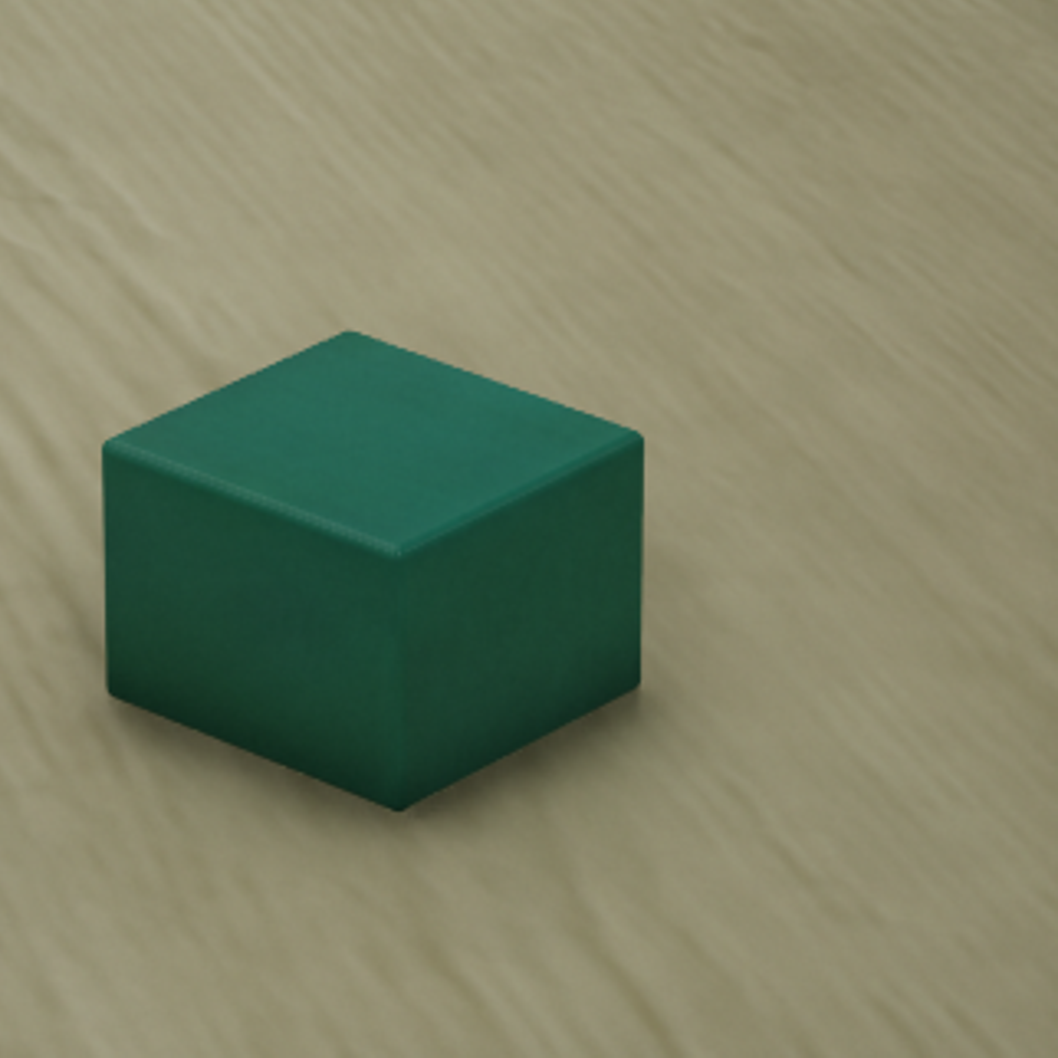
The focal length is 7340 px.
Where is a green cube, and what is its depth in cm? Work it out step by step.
Pixel: (438, 527)
Opposite edges: (105, 571), (643, 571)
Size in pixels = 643 − 105 = 538 px
Actual size ≈ 4.6 cm
Distance from the camera = focal length × actual size ÷ size in pixels = 7340 × 4.6 ÷ 538 = 62.8 cm
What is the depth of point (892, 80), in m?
0.760
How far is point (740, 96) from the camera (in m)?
0.757
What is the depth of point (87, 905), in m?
0.600
